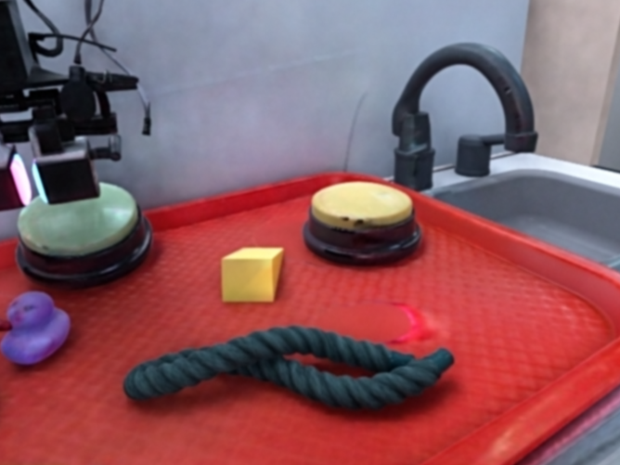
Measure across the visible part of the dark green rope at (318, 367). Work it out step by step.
Actual span ≈ 12.9 cm
Opposite edges: (151, 359), (442, 373)
Span in pixels = √((442 - 151)² + (373 - 359)²) = 291 px
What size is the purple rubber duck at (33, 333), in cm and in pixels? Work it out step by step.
Actual span ≈ 3.1 cm
Opposite edges: (9, 305), (51, 353)
Span in pixels = √((51 - 9)² + (353 - 305)²) = 64 px
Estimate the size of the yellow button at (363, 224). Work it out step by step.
Actual span ≈ 8.4 cm
Opposite edges: (304, 224), (418, 224)
Span in pixels = 418 - 304 = 114 px
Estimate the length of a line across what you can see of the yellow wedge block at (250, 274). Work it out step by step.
Actual span ≈ 3.6 cm
Opposite edges: (221, 274), (278, 274)
Span in pixels = 278 - 221 = 57 px
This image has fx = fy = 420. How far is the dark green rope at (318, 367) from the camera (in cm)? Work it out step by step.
Distance from the camera = focal length × actual span / span in pixels = 420 × 12.9 / 291 = 18.6 cm
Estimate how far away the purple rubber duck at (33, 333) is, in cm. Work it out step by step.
Distance from the camera = focal length × actual span / span in pixels = 420 × 3.1 / 64 = 20.3 cm
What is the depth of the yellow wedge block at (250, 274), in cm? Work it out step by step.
Distance from the camera = focal length × actual span / span in pixels = 420 × 3.6 / 57 = 26.5 cm
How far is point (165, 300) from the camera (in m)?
0.26
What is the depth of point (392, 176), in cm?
46.4
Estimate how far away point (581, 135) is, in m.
0.48
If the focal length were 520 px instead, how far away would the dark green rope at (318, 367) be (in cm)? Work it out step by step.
Distance from the camera = focal length × actual span / span in pixels = 520 × 12.9 / 291 = 23.1 cm
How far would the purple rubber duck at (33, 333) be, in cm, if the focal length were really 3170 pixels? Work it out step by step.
Distance from the camera = focal length × actual span / span in pixels = 3170 × 3.1 / 64 = 153.5 cm
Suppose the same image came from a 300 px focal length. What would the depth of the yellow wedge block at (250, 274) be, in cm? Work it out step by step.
Distance from the camera = focal length × actual span / span in pixels = 300 × 3.6 / 57 = 18.9 cm
